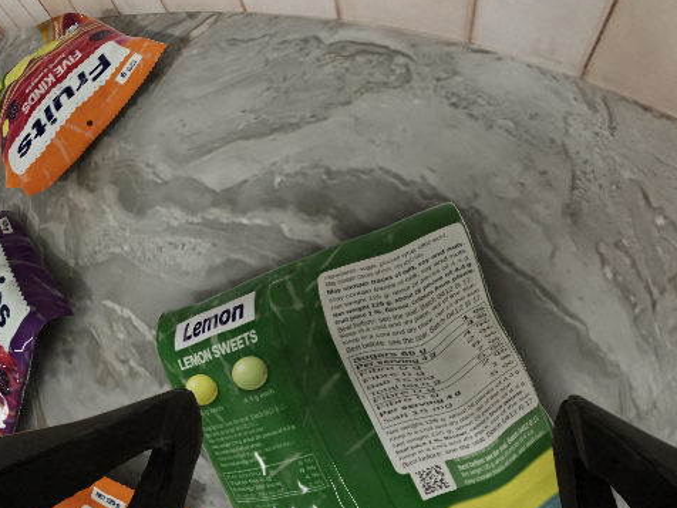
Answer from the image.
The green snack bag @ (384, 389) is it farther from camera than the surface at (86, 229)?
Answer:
no
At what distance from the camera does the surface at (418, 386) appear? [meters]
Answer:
~0.114 meters
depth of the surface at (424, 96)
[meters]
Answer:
~0.174 meters
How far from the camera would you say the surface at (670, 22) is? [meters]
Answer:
~0.106 meters
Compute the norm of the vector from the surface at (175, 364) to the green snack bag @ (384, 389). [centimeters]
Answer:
~7.7 centimeters
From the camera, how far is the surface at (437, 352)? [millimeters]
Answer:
~119 millimeters
